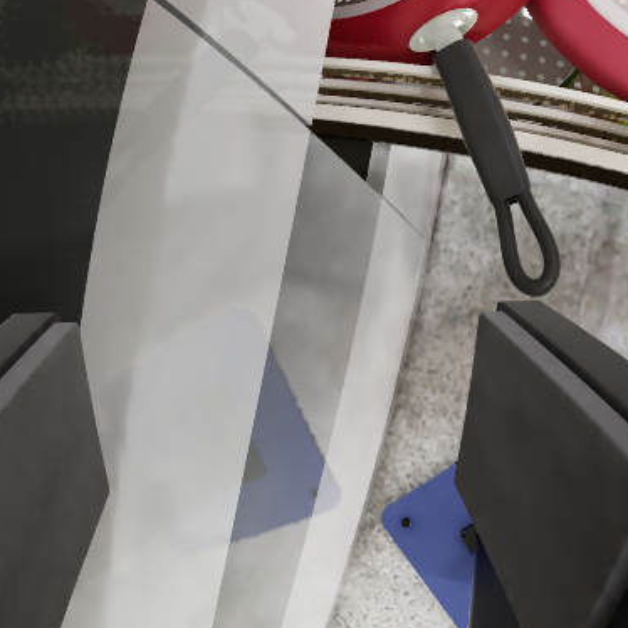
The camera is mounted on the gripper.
Please tell me the depth of the spot at pixel 140,14 as seen from the camera. Give it in cm. Digits only.
9.8
Am I right that the spot at pixel 509,482 is closer to the camera than the spot at pixel 323,98, or not? Return a boolean.
True
Please report the distance between the lens and the spot at pixel 583,51. Give it in cm. Digits only.
28.0
Of the spot at pixel 610,447 and the spot at pixel 380,68, which has the smaller depth?
spot at pixel 610,447
Give me the range from the camera to the spot at pixel 39,204. Give it in cm. Digits only.
8.7
